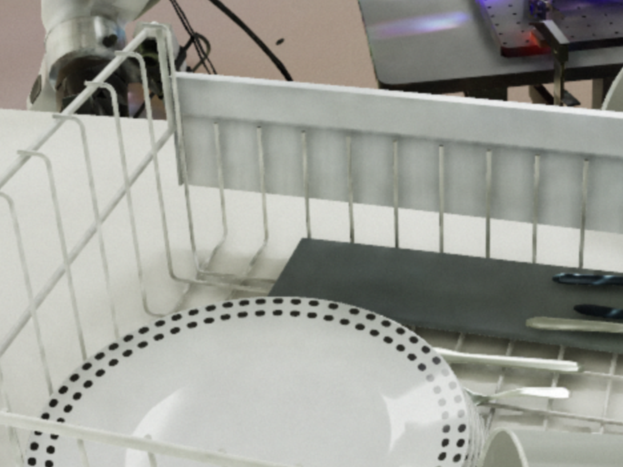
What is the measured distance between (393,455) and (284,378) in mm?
101

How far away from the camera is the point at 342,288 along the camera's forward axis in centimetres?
95.9

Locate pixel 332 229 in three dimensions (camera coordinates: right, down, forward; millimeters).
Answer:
(17, -3, 1049)

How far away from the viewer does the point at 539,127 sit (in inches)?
36.00

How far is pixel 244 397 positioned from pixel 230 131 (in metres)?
0.257

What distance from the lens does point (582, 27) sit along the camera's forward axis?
1505 millimetres

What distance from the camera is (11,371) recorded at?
925 millimetres

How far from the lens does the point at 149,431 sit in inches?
31.65

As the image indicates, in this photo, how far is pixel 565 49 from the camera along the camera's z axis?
1.409 m

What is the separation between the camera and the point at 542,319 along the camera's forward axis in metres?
0.907

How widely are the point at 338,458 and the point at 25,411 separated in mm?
236

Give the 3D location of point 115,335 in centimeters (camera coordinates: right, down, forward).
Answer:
(-13.5, 7.0, 91.7)

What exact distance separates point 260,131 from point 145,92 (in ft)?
0.364

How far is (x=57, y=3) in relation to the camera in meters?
1.414
